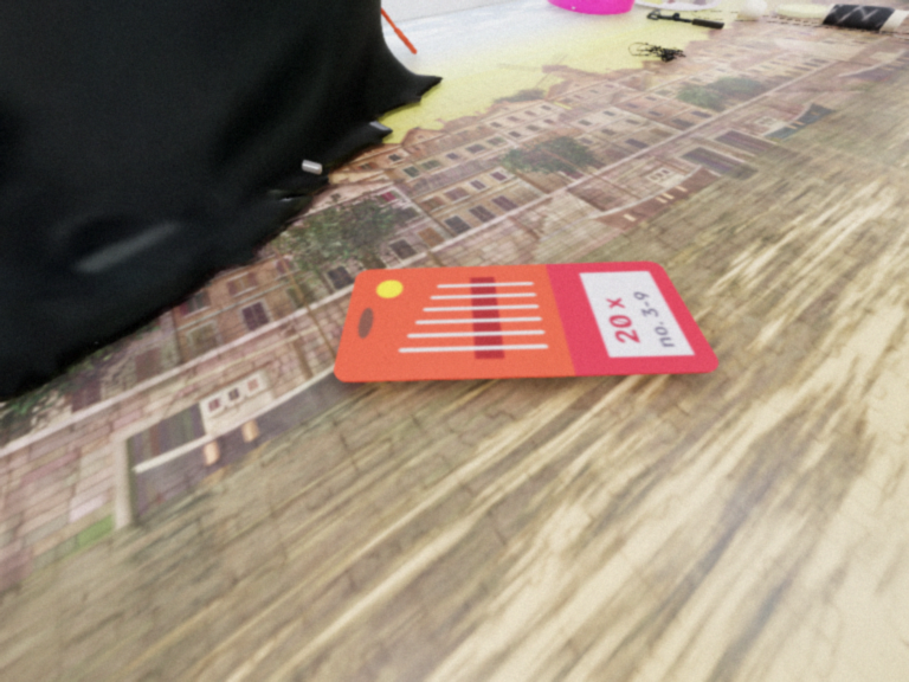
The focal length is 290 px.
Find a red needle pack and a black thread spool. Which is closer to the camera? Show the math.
Red needle pack: pixel (420, 343), depth ≈ 7.6 cm
Black thread spool: pixel (868, 18), depth ≈ 24.7 cm
Depths: 7.6 < 24.7
Closer: red needle pack
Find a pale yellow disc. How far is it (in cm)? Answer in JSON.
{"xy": [801, 12], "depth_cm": 28.0}
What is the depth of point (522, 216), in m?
0.117
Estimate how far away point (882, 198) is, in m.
0.118
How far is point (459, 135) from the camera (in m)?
0.160
